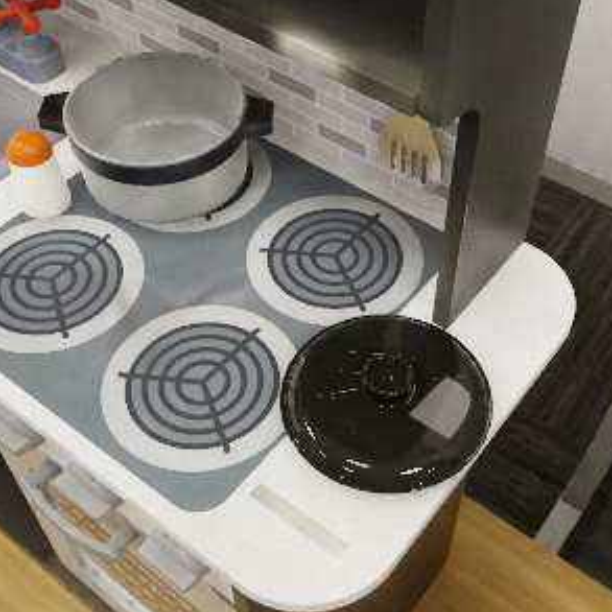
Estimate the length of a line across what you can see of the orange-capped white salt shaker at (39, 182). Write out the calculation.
Physical span ~ 6.2 cm
Edges: (20, 131), (52, 216)
Apparent span = sqrt((52 - 20)**2 + (216 - 131)**2) = 91 px
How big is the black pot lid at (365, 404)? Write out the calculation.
Physical span ~ 12.2 cm
Edges: (279, 404), (492, 404)
Apparent span = 492 - 279 = 213 px
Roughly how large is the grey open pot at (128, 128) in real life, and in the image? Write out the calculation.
Physical span ~ 12.8 cm
Edges: (87, 184), (233, 74)
Apparent span = sqrt((233 - 87)**2 + (184 - 74)**2) = 183 px
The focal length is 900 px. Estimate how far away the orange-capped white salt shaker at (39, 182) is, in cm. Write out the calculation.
Depth = focal length * physical span / apparent span = 900 * 6.2 / 91 = 61.3 cm
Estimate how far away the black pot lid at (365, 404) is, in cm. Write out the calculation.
Depth = focal length * physical span / apparent span = 900 * 12.2 / 213 = 51.5 cm
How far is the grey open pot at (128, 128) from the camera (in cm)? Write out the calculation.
Depth = focal length * physical span / apparent span = 900 * 12.8 / 183 = 63.0 cm
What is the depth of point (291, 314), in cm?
56.6
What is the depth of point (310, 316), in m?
0.566
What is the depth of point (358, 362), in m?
0.522
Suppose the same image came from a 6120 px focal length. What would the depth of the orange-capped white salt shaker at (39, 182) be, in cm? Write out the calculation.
Depth = focal length * physical span / apparent span = 6120 * 6.2 / 91 = 417.0 cm
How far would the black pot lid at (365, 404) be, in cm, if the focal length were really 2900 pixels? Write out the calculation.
Depth = focal length * physical span / apparent span = 2900 * 12.2 / 213 = 166.1 cm
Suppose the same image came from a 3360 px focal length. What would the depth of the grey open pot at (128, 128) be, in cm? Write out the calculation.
Depth = focal length * physical span / apparent span = 3360 * 12.8 / 183 = 235.0 cm
